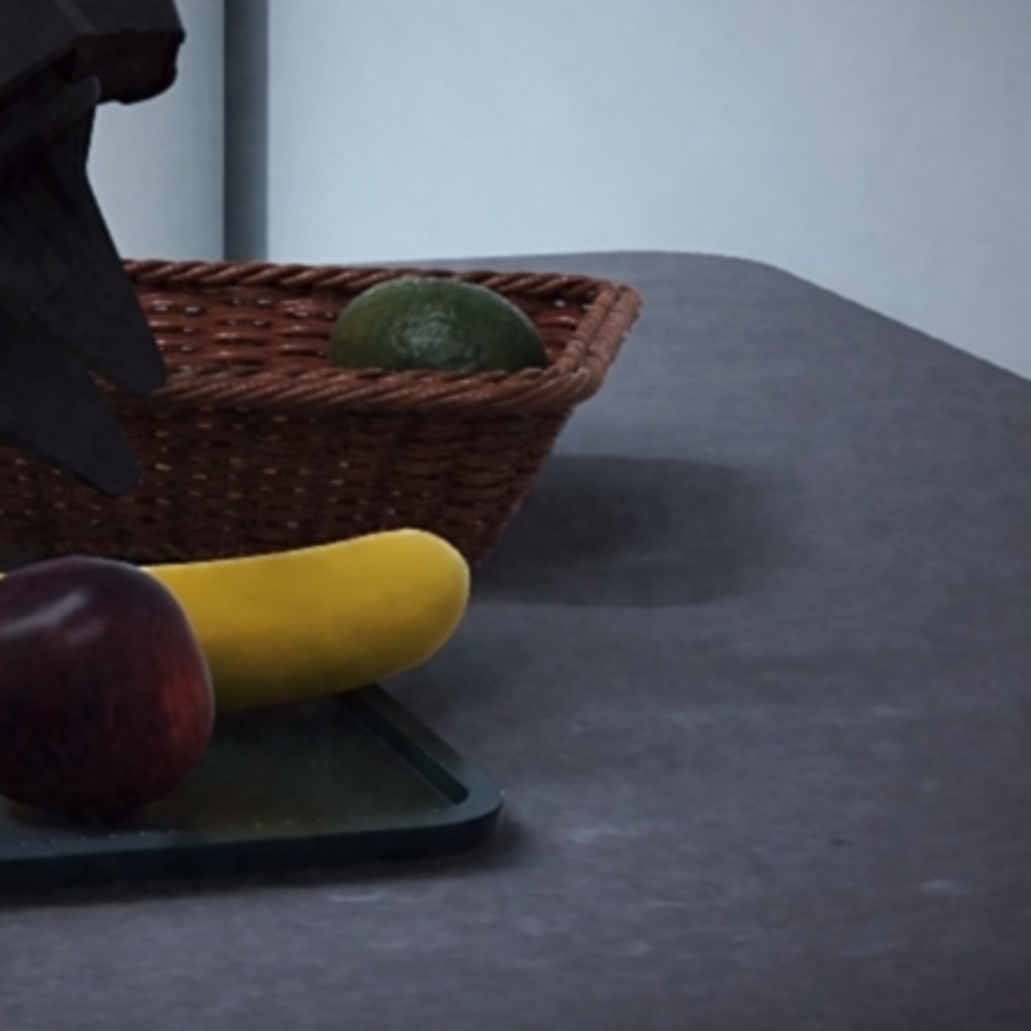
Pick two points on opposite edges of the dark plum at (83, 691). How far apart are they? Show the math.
Actual span ≈ 6.3 cm
Endpoints: (68, 557), (97, 816)
Span in the image = √((97 - 68)² + (816 - 557)²) = 261 px
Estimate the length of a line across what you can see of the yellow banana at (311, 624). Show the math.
Actual span ≈ 3.8 cm
Endpoints: (301, 551), (322, 694)
Span in the image = √((322 - 301)² + (694 - 551)²) = 145 px
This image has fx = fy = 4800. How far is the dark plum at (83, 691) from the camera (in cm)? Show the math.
Depth = focal length × actual span / span in the image = 4800 × 6.3 / 261 = 115.9 cm
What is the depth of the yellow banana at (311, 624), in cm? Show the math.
Depth = focal length × actual span / span in the image = 4800 × 3.8 / 145 = 125.8 cm
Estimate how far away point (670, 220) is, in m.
2.156
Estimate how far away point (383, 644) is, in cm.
126.6
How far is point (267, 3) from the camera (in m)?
2.755
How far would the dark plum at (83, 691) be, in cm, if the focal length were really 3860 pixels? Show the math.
Depth = focal length × actual span / span in the image = 3860 × 6.3 / 261 = 93.2 cm
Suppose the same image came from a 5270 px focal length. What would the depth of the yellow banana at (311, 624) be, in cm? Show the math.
Depth = focal length × actual span / span in the image = 5270 × 3.8 / 145 = 138.1 cm
